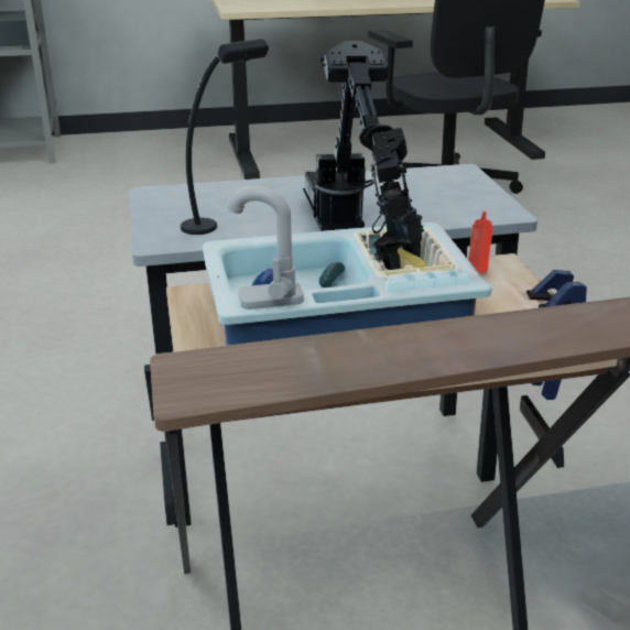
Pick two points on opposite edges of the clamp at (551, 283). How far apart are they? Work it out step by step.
True size ≈ 7.6 cm
Opposite edges: (531, 299), (569, 270)
Size in pixels = sqrt((569 - 531)^2 + (299 - 270)^2) = 48 px
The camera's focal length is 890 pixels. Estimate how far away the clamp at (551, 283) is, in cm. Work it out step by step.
Distance = focal length * true size / size in pixels = 890 * 7.6 / 48 = 140.9 cm
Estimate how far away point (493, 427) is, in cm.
206.2
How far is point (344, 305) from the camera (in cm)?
123.6
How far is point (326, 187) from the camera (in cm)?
168.9
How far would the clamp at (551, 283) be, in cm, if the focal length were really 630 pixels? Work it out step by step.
Distance = focal length * true size / size in pixels = 630 * 7.6 / 48 = 99.8 cm
